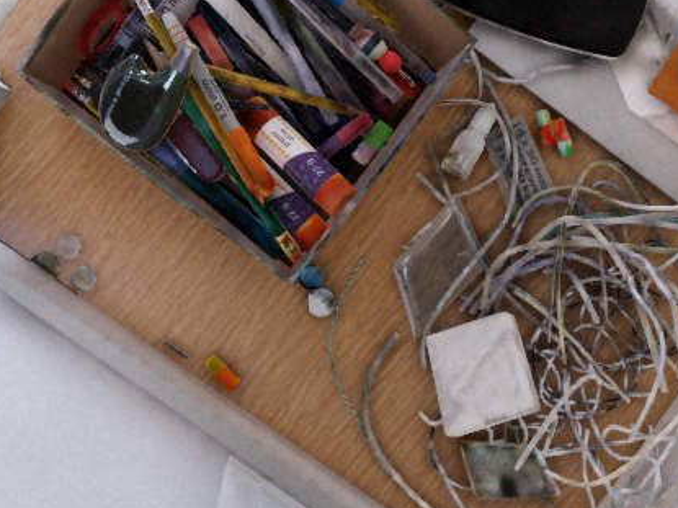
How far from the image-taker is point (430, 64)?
0.60 meters

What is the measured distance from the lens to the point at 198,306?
59.6 cm

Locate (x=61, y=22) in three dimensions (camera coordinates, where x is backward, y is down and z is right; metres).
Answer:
(-0.492, -0.150, -0.180)

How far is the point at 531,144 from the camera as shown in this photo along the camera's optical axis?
1.990 feet

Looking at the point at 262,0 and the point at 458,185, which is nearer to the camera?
the point at 262,0

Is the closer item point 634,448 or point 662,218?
point 662,218

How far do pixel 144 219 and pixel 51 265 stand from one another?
0.256 feet

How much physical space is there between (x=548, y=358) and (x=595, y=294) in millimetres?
64

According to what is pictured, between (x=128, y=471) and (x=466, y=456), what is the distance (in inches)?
11.25

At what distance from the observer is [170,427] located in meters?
0.50

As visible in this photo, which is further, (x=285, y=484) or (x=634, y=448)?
(x=634, y=448)

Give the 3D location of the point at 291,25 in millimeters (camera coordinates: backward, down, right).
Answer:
(-536, -161, -33)

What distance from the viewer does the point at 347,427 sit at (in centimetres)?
60.9

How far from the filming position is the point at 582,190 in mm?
590

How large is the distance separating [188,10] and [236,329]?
9.42 inches

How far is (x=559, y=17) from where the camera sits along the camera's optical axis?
0.57 meters

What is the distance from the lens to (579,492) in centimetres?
62.7
